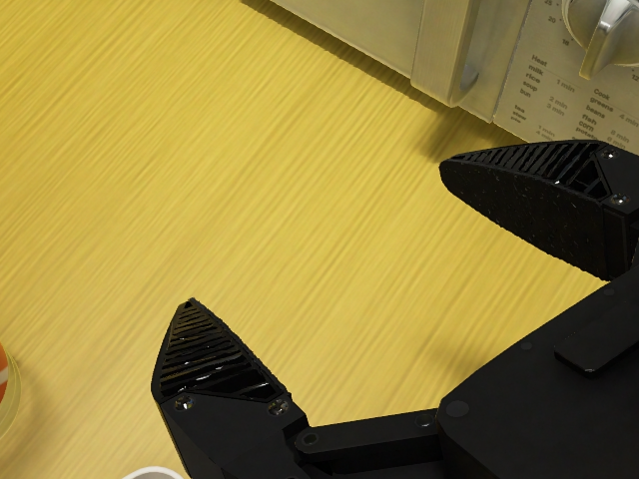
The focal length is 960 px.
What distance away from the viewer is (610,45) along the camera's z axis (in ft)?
1.289

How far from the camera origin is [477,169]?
0.977ft

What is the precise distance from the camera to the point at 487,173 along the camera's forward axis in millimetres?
294

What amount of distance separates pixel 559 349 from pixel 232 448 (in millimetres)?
75

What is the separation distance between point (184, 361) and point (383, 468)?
0.064 meters

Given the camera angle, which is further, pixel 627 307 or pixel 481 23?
pixel 481 23

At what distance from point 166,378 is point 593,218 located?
123mm

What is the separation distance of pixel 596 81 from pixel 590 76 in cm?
3.5

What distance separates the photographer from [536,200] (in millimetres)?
281

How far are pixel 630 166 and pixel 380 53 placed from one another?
0.272 m

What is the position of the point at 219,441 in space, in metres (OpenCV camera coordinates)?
(-0.023, 0.046, 0.216)

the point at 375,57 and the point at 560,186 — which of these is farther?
the point at 375,57

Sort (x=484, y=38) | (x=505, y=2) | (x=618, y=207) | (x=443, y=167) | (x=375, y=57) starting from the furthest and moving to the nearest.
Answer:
(x=375, y=57) > (x=484, y=38) > (x=505, y=2) > (x=443, y=167) > (x=618, y=207)

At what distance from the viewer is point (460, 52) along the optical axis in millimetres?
425

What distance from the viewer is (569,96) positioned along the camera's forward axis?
1.500ft

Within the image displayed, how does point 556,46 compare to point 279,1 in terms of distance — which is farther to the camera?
point 279,1

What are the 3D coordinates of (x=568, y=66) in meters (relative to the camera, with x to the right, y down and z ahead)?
(0.115, -0.080, 0.441)

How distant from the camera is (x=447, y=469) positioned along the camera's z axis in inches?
7.57

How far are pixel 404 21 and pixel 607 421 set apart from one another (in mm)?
345

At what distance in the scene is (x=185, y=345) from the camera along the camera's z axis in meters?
0.252

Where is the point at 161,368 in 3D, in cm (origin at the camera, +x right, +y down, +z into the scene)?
(-4.1, 3.3, 24.6)

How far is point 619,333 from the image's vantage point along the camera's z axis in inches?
7.52

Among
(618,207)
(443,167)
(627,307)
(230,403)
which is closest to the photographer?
(627,307)
